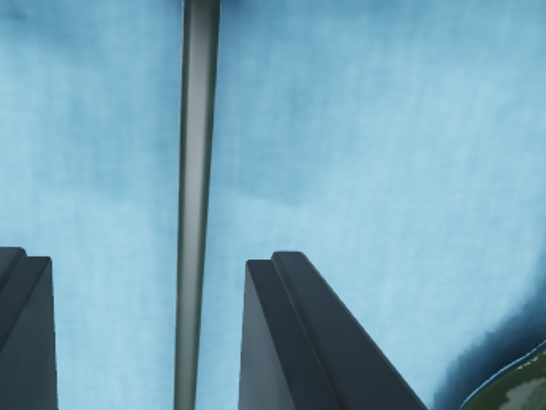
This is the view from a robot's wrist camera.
### Compute the depth of point column 242, row 223 in camera coordinates. Don't use digits.
One hundred ten millimetres.

### From the camera, how far is point column 98, row 167? Don't use digits.
One hundred one millimetres.

### depth check: point column 436, row 355 vs point column 26, row 211, which is farther
Point column 436, row 355.

